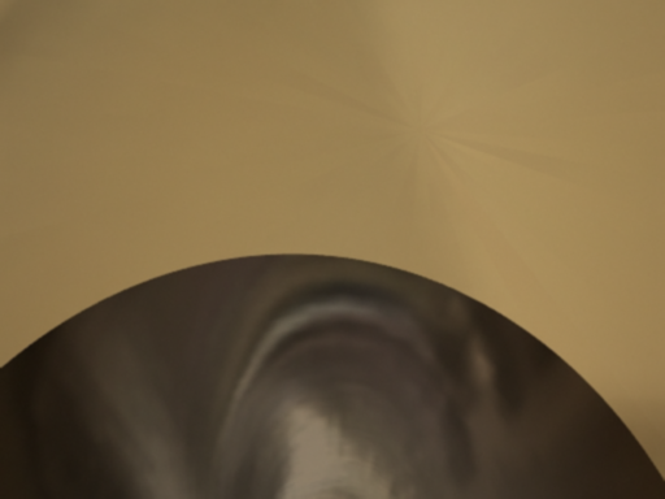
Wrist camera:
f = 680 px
Is it more than 10 centimetres from the camera to point (346, 498)? Write 1 for yes and 0 for no.
1
From where this photo was taken, how far away is point (278, 465)?
about 11.8 centimetres
Along the viewing direction, how far away is point (320, 250)?
about 1.8 centimetres
How far are point (543, 395) and point (311, 246) from each other?
about 5.3 centimetres
i need the depth for point (311, 246)
about 1.8 centimetres
At what distance from the camera does point (543, 395) appear?
about 6.5 centimetres
Calculate the distance from point (346, 498) to point (278, 465).
about 3.5 centimetres
